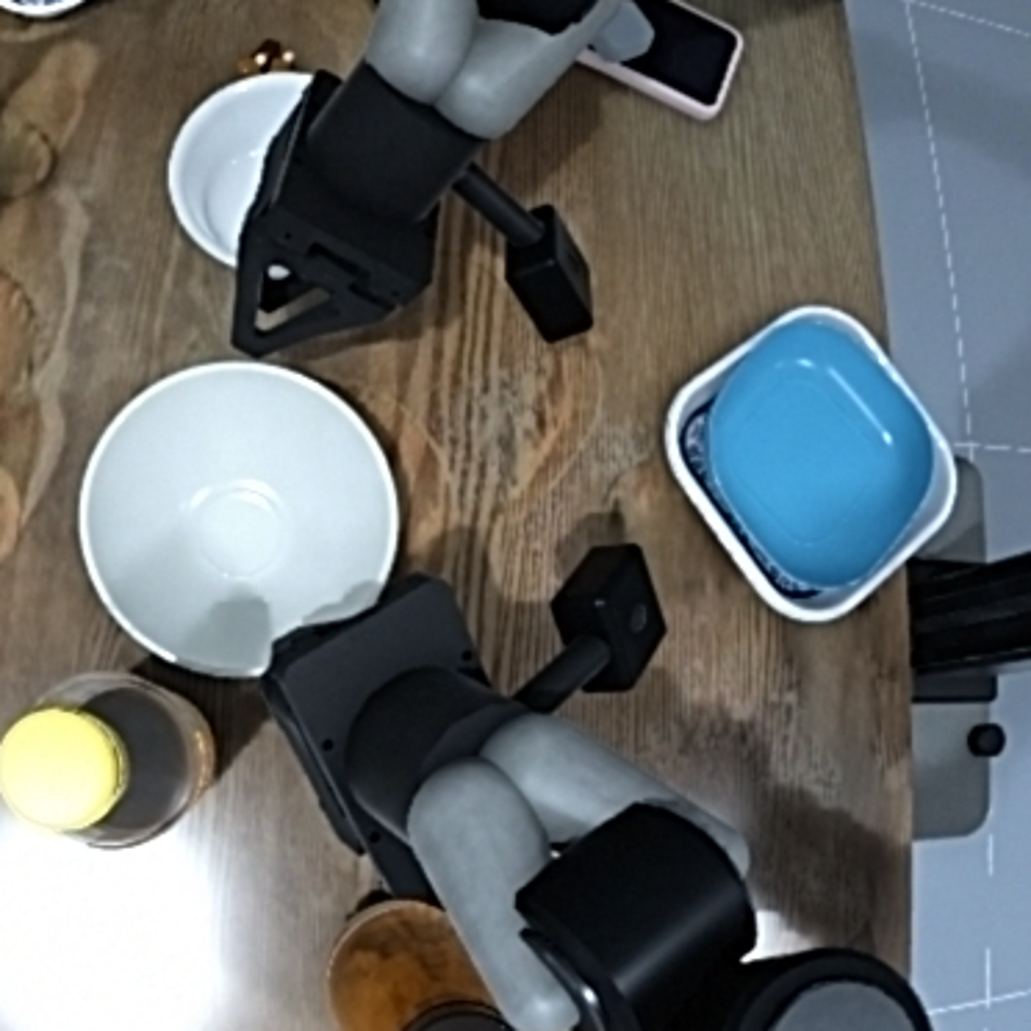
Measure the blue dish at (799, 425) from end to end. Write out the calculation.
Real span ≈ 13.0 cm
Edges: (734, 371), (900, 537)
Apparent span = √((900 − 734)² + (537 − 371)²) = 235 px
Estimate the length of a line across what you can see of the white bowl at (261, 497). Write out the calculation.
Real span ≈ 14.4 cm
Edges: (100, 596), (368, 428)
Apparent span = √((368 − 100)² + (596 − 428)²) = 316 px
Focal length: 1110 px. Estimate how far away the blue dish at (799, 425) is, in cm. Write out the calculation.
Depth = focal length × real span ÷ apparent span = 1110 × 13.0 ÷ 235 = 61.4 cm
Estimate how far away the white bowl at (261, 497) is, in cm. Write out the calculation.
Depth = focal length × real span ÷ apparent span = 1110 × 14.4 ÷ 316 = 50.6 cm
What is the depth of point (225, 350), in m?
0.561
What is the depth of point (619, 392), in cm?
60.8
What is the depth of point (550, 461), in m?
0.587
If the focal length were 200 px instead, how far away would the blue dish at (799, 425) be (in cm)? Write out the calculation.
Depth = focal length × real span ÷ apparent span = 200 × 13.0 ÷ 235 = 11.1 cm
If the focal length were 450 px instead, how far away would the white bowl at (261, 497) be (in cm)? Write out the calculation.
Depth = focal length × real span ÷ apparent span = 450 × 14.4 ÷ 316 = 20.5 cm
